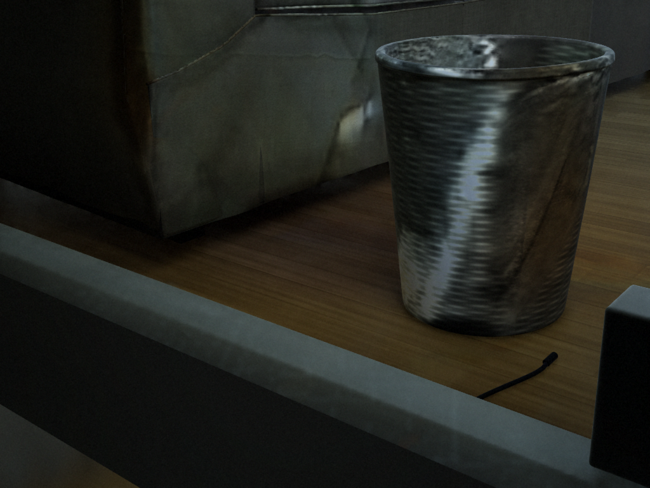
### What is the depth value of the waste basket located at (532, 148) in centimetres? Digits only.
92

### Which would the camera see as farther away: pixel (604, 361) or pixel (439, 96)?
pixel (439, 96)

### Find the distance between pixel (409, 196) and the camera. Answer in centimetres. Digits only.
100

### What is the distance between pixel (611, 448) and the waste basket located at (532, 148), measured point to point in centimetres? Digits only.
49

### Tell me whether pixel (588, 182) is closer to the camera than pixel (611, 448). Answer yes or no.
no

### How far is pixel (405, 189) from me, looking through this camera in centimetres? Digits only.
101

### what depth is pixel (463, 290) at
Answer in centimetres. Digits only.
101

